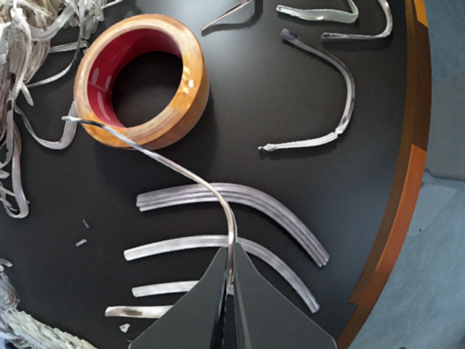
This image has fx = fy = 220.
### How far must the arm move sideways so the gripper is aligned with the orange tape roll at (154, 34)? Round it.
About 6 cm left, I think.

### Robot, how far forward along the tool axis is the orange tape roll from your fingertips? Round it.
Close to 8 cm.

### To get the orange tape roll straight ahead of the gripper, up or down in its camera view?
Up, in the camera frame.

